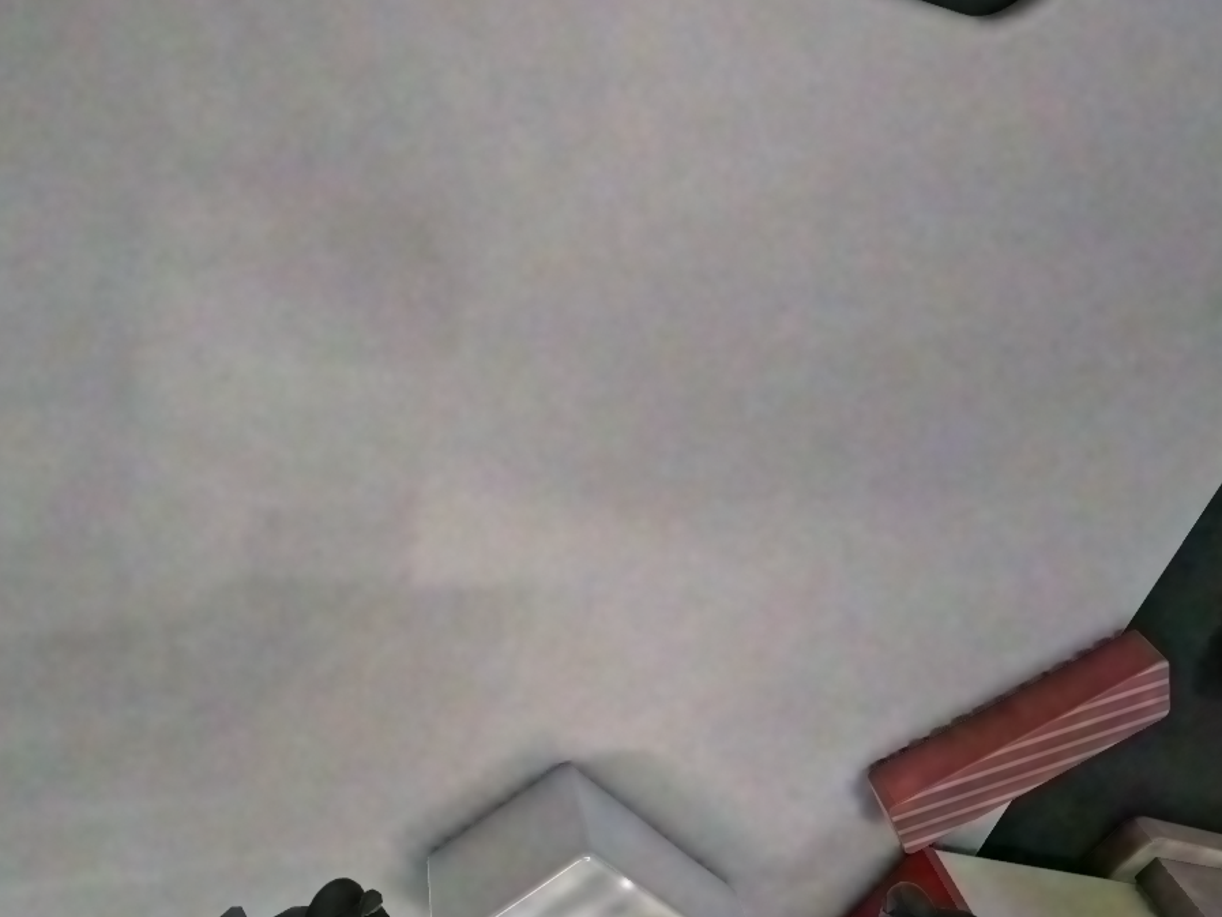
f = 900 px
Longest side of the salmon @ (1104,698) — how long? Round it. 8 cm
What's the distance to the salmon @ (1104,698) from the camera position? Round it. 21 cm
